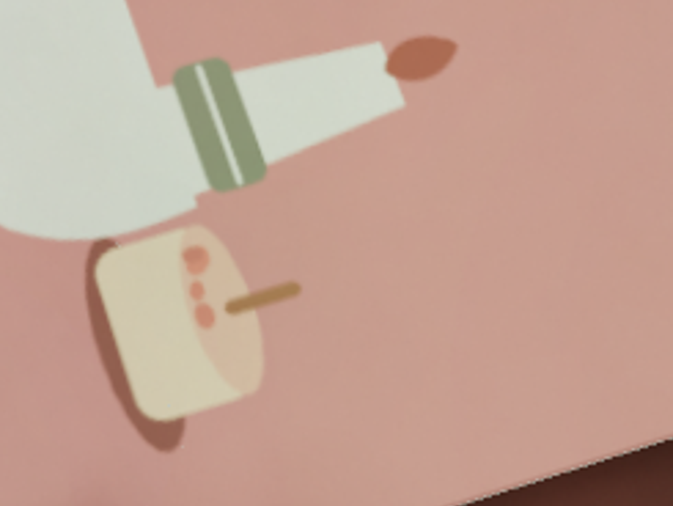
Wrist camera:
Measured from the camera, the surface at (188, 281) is 18 cm away.
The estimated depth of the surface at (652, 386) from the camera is 18 cm.
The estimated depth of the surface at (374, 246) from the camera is 18 cm.
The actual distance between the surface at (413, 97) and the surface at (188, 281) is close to 3 cm.
